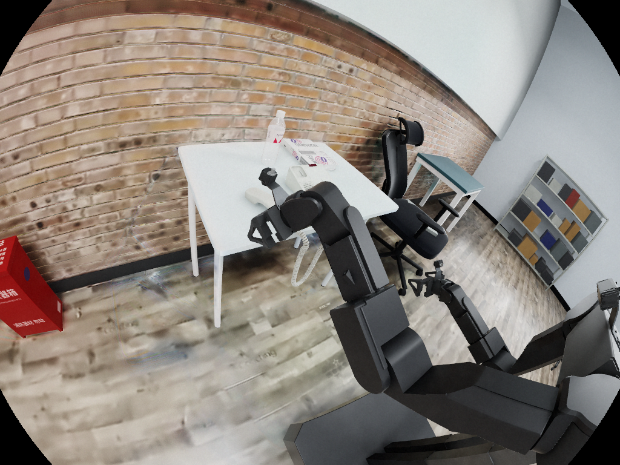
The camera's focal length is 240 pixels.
Input: Which one's nearer, the white coiled phone cord located at 318,254 or the office chair located at 417,236?
Output: the white coiled phone cord
Input: Measure the straight-line distance from the office chair located at 417,236 to the white coiled phone cord located at 318,254. Round it. Spell it out.
Output: ninety centimetres
Input: Camera distance of the white telephone handset located at 254,194? Round it. Spell it out.
Output: seventy-one centimetres
Input: Looking at this photo, what's the depth of the clear plastic water bottle located at 275,129? Round it. Spell it out.
Output: eighty-two centimetres
Input: depth from camera for point 321,395
Round it. Spell it out.
Output: one hundred two centimetres
